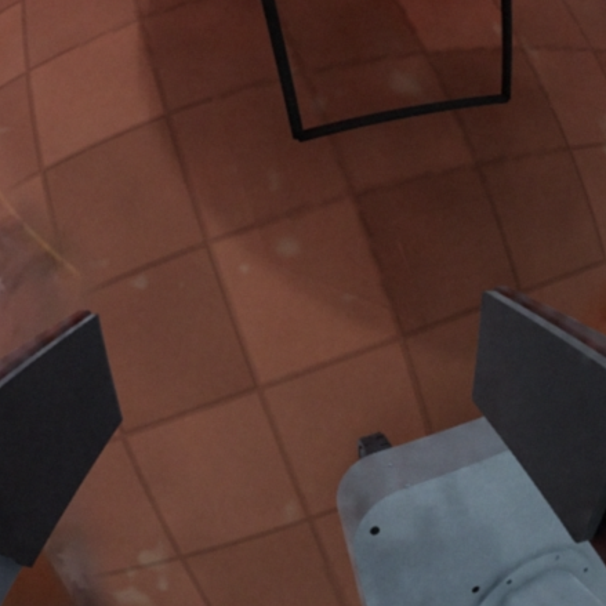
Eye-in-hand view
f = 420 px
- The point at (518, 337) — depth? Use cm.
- 7.3 cm.
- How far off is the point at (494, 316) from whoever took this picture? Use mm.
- 84 mm.
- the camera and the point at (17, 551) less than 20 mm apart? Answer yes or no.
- No.
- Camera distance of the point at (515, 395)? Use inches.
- 2.9 in.
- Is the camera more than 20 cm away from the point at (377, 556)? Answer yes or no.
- Yes.
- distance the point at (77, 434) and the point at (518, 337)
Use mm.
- 89 mm.
